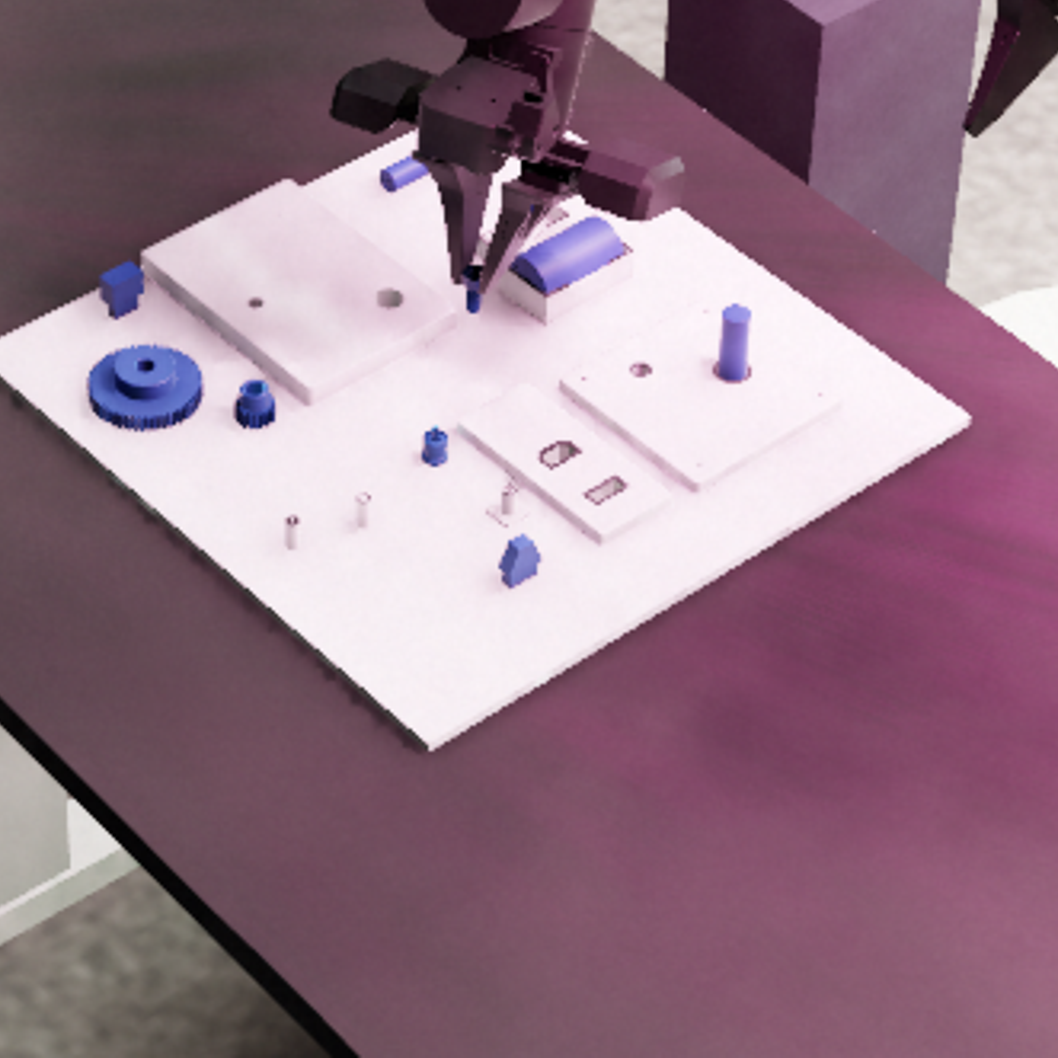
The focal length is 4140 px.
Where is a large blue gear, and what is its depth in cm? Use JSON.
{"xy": [142, 375], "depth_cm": 221.2}
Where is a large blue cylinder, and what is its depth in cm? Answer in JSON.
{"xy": [583, 241], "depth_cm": 229.1}
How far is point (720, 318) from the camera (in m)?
2.280
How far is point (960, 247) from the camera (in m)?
3.631
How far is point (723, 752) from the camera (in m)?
2.045
